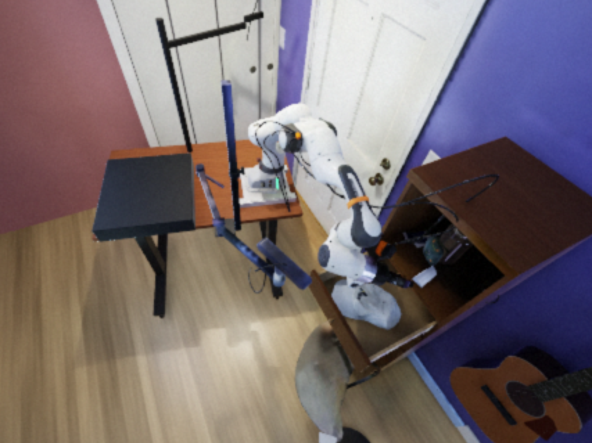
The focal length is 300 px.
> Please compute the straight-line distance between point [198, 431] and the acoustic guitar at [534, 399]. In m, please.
1.58 m.
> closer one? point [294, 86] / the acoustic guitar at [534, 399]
The acoustic guitar at [534, 399].
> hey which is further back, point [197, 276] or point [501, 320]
Point [197, 276].
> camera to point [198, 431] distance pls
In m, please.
1.66 m.
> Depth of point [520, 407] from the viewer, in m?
1.20 m.
